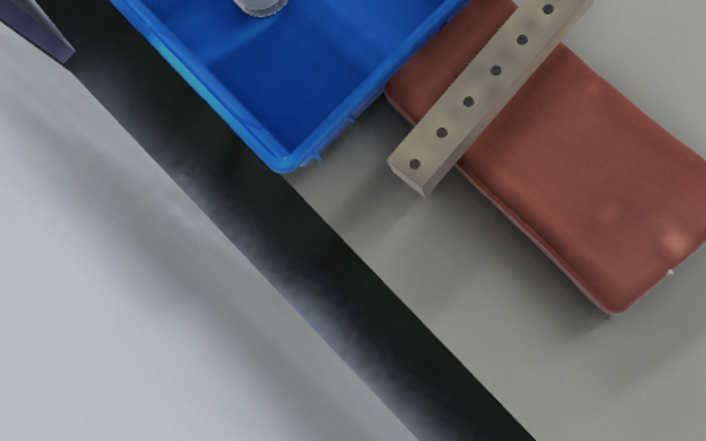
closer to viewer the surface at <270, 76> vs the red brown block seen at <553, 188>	The red brown block seen at <553, 188>
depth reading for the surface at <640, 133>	47.5 centimetres
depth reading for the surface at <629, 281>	45.1 centimetres
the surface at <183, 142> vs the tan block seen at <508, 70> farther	The surface at <183, 142>
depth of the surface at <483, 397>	123.8 centimetres
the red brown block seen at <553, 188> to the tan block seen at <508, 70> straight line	8.8 centimetres
